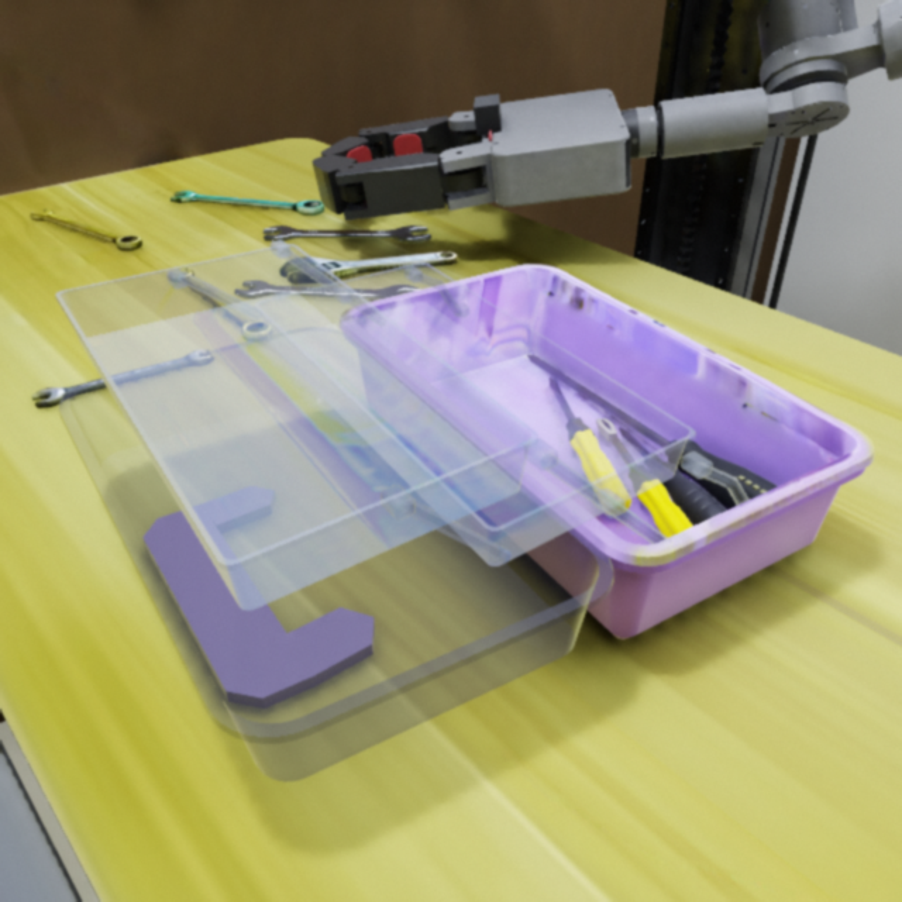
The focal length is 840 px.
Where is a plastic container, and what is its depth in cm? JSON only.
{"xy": [337, 513], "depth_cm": 31.2}
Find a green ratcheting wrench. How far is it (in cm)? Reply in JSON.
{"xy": [306, 210], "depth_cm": 84.9}
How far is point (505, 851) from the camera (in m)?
0.307
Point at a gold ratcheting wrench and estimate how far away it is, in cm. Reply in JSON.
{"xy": [124, 241], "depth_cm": 77.7}
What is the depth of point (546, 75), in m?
1.383
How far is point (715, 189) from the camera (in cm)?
99.2
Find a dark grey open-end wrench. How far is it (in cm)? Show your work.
Location: (409, 231)
Edges: (273, 234), (430, 234)
Size in the image = 430 - 273 = 157 px
Actual size ≈ 15.0 cm
Distance = focal length × actual size / size in the image = 840 × 15.0 / 157 = 80.3 cm
